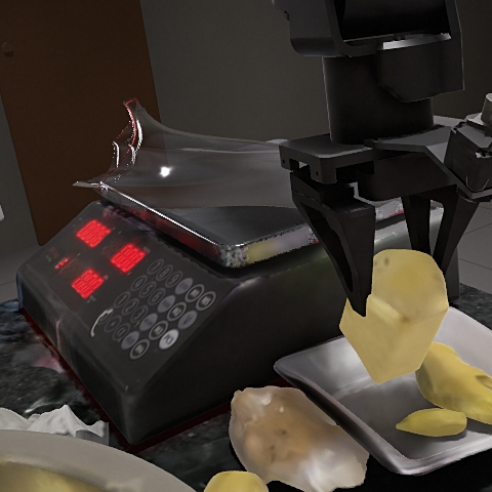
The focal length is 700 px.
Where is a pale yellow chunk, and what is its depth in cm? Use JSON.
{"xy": [416, 300], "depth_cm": 38.9}
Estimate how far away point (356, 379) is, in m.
0.487
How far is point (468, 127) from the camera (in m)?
0.301
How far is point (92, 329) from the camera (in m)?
0.516
